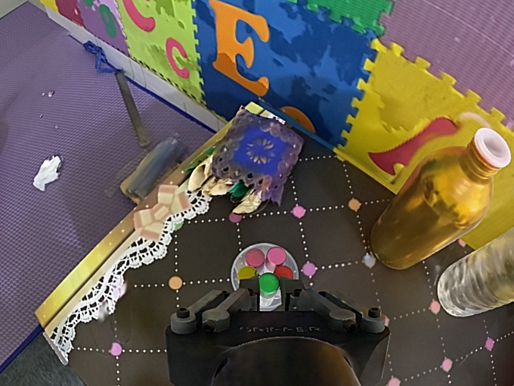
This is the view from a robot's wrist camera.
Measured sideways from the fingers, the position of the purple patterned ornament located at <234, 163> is 3 centimetres to the left.
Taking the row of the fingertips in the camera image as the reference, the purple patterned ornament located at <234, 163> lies above it.
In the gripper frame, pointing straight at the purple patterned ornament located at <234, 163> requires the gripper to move up.
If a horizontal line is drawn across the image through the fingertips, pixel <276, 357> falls below it.
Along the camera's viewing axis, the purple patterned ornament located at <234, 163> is 35 centimetres out.
